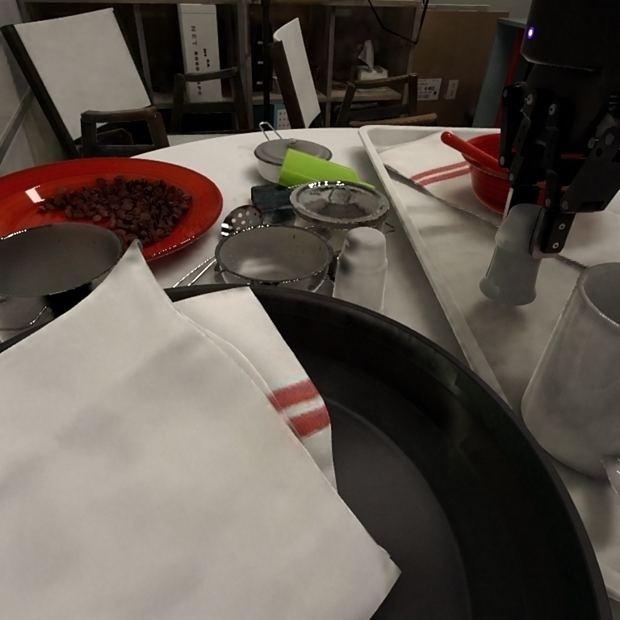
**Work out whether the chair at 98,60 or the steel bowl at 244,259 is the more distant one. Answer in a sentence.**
The chair is the farther one.

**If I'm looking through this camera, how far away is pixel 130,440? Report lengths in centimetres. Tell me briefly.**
About 17.7 cm from the camera.

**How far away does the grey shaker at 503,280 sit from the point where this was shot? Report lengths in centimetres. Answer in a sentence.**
That's 36.6 cm.

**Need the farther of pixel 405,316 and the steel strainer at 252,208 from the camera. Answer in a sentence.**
The more distant is the steel strainer at 252,208.

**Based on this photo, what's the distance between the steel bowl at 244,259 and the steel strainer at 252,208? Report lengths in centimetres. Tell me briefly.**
Approximately 8.2 cm.

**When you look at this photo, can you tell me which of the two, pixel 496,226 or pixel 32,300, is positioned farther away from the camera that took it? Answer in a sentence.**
I'd go with pixel 496,226.

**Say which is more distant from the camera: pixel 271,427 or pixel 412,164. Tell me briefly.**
Pixel 412,164, by depth.

